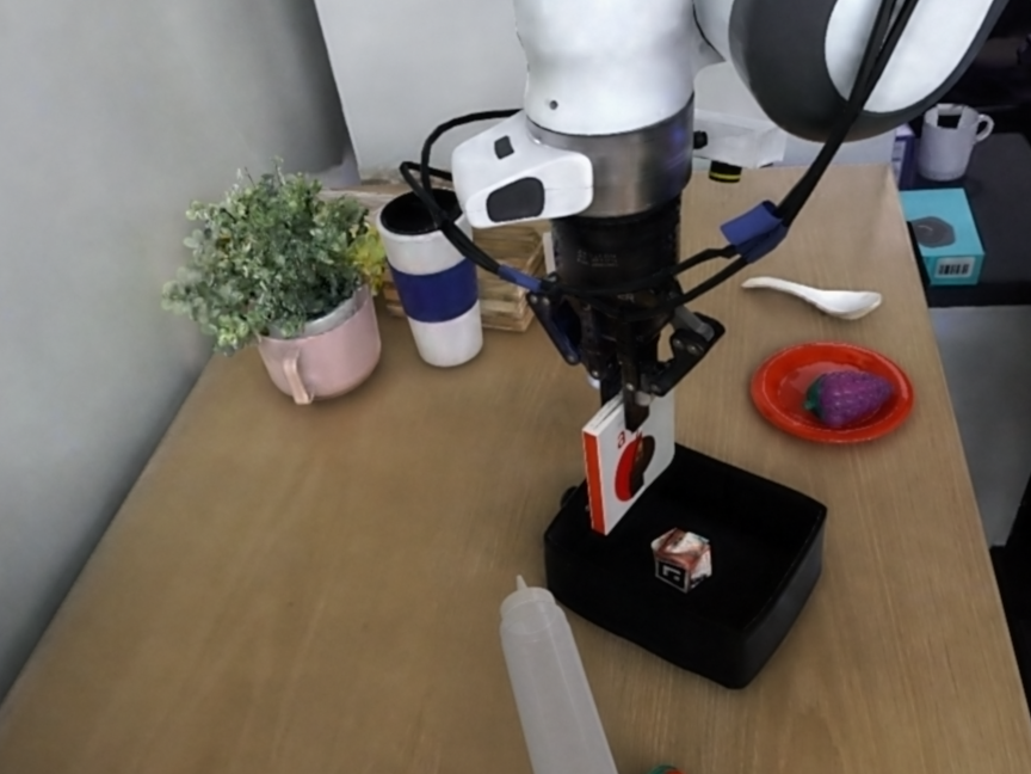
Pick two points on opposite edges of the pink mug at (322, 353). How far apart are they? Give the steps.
Real span ≈ 11.7 cm
Edge pixels: (272, 379), (377, 327)
Span in the image = √((377 − 272)² + (379 − 327)²) = 117 px
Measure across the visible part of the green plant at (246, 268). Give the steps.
Real span ≈ 19.7 cm
Edge pixels: (164, 297), (368, 226)
Span in the image = √((368 − 164)² + (297 − 226)²) = 216 px
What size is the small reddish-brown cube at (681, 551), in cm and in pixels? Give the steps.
Real span ≈ 4.6 cm
Edge pixels: (678, 529), (687, 591)
Span in the image = √((687 − 678)² + (591 − 529)²) = 63 px
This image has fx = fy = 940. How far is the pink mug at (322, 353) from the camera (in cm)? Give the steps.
Distance = focal length × real span ÷ span in the image = 940 × 11.7 ÷ 117 = 94.0 cm
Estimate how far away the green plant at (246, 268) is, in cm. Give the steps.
Distance = focal length × real span ÷ span in the image = 940 × 19.7 ÷ 216 = 85.7 cm
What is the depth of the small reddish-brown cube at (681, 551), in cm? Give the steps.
Distance = focal length × real span ÷ span in the image = 940 × 4.6 ÷ 63 = 68.6 cm
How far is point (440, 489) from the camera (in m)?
0.83
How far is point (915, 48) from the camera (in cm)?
36.8
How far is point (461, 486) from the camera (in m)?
0.83
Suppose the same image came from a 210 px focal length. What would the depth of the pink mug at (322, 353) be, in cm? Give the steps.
Distance = focal length × real span ÷ span in the image = 210 × 11.7 ÷ 117 = 21.0 cm
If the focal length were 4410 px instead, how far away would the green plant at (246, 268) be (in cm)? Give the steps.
Distance = focal length × real span ÷ span in the image = 4410 × 19.7 ÷ 216 = 402.2 cm
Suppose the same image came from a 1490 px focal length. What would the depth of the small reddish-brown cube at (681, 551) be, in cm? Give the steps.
Distance = focal length × real span ÷ span in the image = 1490 × 4.6 ÷ 63 = 108.8 cm
